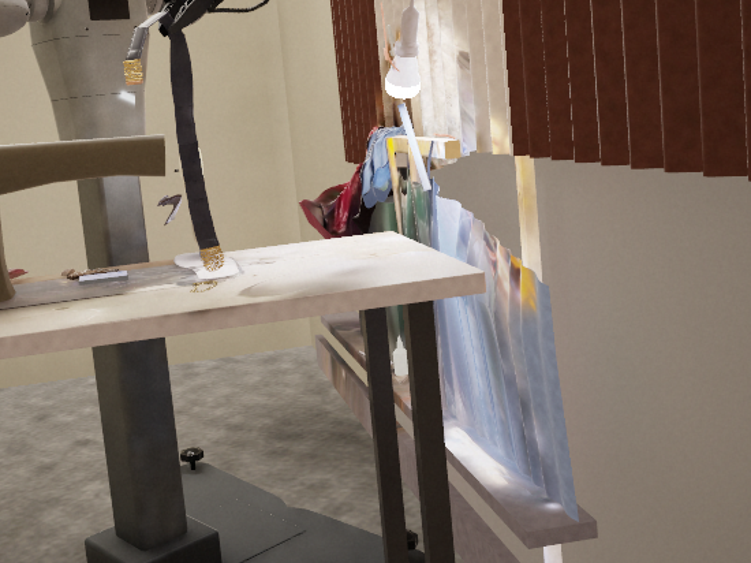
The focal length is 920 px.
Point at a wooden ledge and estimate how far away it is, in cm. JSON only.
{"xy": [505, 488], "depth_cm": 141.3}
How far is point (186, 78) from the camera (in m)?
1.369
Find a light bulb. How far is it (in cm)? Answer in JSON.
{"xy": [408, 25], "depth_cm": 157.8}
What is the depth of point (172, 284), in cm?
148.7
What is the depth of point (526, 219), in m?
1.469
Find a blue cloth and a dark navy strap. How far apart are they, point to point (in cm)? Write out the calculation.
Blue cloth: at (372, 166), depth ≈ 197.9 cm
Dark navy strap: at (180, 73), depth ≈ 136.8 cm
Offset across the image ≈ 38.4 cm
Depth offset = 197.9 - 136.8 = 61.1 cm
Straight-line distance = √(offset across the image² + depth offset²) = √(38.4² + 61.1²) = 72.2 cm
